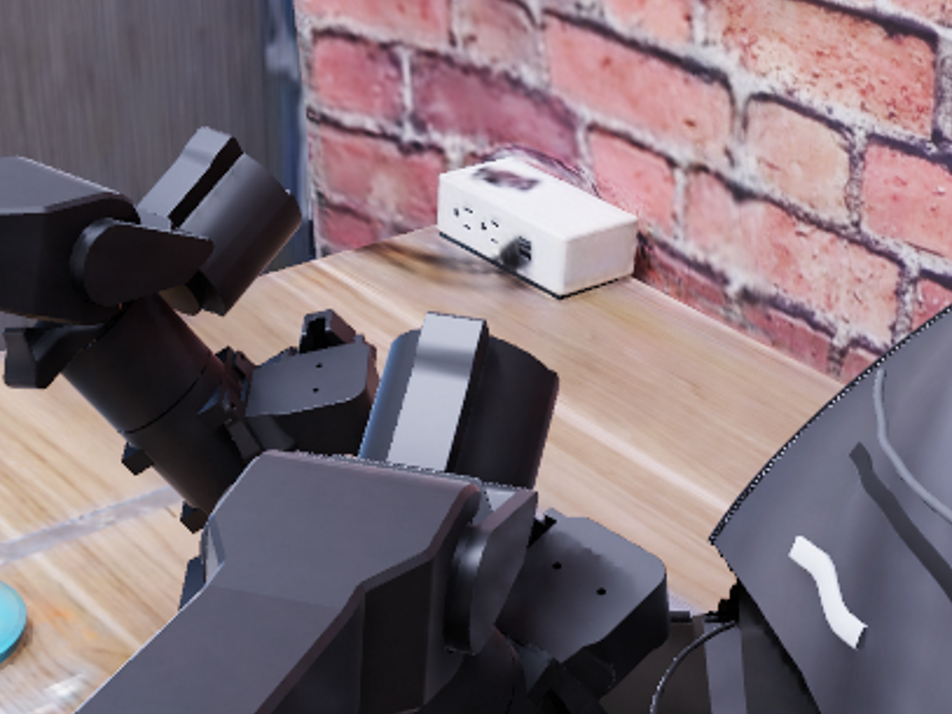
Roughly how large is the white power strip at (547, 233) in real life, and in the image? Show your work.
True span ≈ 15.6 cm
Opposite edges: (440, 182), (629, 273)
Span in pixels = sqrt((629 - 440)^2 + (273 - 182)^2) = 210 px
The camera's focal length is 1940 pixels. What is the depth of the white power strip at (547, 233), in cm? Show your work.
Distance from the camera = focal length * true span / span in pixels = 1940 * 15.6 / 210 = 144.1 cm
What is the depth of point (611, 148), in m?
1.366
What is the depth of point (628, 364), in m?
1.273
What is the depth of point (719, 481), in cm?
115.4
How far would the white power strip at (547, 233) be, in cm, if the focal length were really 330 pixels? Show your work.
Distance from the camera = focal length * true span / span in pixels = 330 * 15.6 / 210 = 24.5 cm
